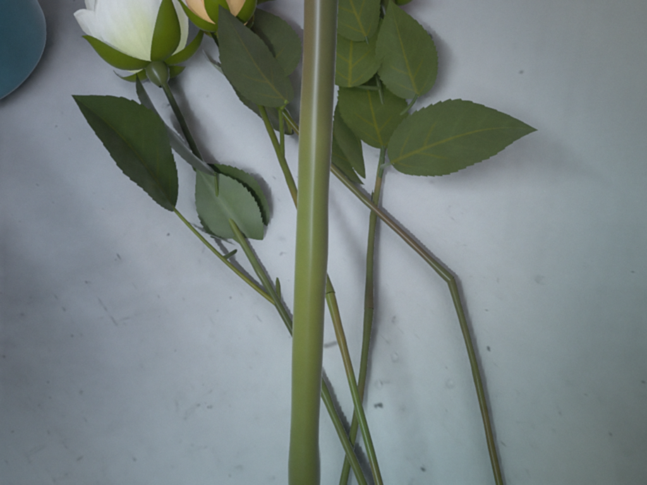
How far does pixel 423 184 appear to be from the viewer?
0.360 m

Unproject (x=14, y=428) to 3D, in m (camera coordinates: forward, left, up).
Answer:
(0.304, 0.135, -0.081)

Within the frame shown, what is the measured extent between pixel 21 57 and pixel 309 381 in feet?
1.135

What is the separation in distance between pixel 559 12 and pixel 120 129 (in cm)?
26.6

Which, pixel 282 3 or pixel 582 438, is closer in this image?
pixel 582 438

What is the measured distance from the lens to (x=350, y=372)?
0.907 ft

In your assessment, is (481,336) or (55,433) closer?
(55,433)

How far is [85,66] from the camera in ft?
1.270

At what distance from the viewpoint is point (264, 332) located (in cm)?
32.5

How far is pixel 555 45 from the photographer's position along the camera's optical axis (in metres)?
0.400

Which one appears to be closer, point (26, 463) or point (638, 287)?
point (26, 463)

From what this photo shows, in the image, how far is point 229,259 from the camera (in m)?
0.340

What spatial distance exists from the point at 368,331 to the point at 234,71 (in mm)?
139

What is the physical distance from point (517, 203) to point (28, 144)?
255 mm

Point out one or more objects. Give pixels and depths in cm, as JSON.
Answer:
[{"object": "white rose", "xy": [146, 31], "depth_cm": 35.3}]

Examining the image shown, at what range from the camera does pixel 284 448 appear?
30.3 centimetres

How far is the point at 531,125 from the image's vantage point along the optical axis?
0.377 meters

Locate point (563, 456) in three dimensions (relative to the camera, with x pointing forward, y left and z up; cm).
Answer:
(30.4, -10.4, -9.3)
